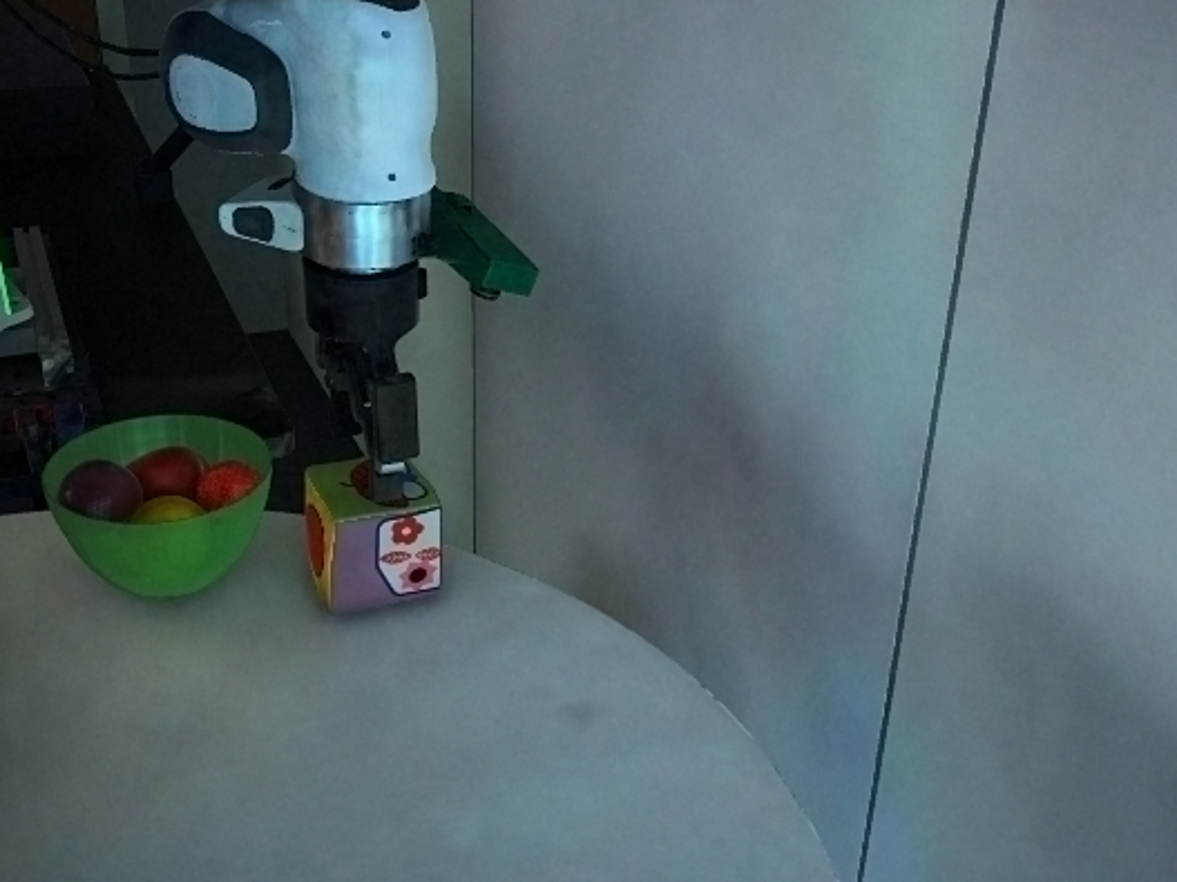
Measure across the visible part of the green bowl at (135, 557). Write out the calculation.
Actual span: about 13.8 cm
Edges: (49, 506), (263, 506)
Apparent span = 263 - 49 = 214 px
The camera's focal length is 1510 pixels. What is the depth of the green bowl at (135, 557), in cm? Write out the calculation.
Distance from the camera = focal length * actual span / apparent span = 1510 * 13.8 / 214 = 97.4 cm
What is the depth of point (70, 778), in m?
0.907
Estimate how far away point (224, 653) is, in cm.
102.2
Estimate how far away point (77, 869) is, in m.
0.845
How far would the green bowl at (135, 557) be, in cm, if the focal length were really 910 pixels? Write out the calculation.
Distance from the camera = focal length * actual span / apparent span = 910 * 13.8 / 214 = 58.7 cm
